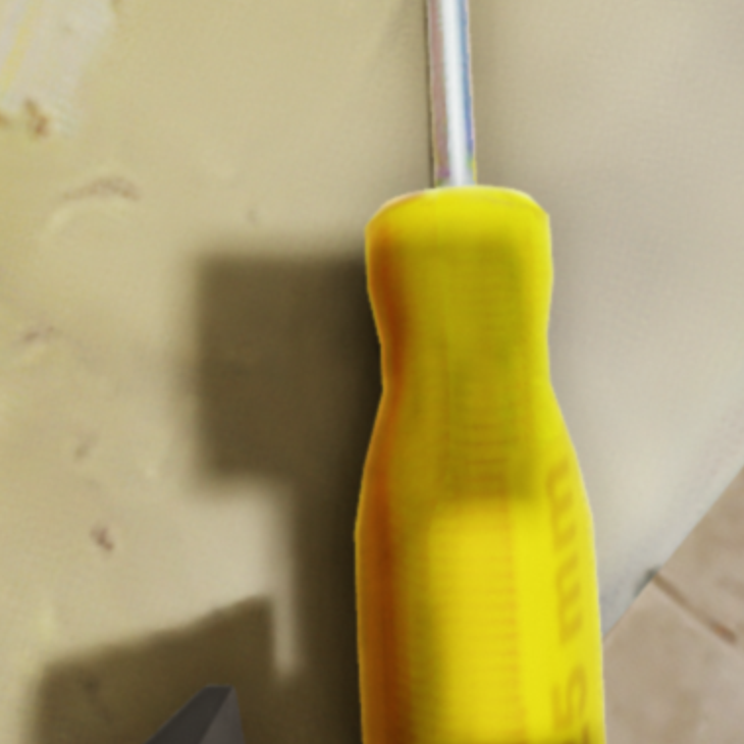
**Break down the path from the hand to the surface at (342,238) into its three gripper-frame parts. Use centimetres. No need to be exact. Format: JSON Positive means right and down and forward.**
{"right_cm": -2, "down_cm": -3, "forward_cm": 7}

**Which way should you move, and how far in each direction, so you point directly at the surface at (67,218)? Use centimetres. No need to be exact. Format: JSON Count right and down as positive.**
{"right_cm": -6, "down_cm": -3}

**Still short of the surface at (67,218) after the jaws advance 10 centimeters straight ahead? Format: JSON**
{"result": false}

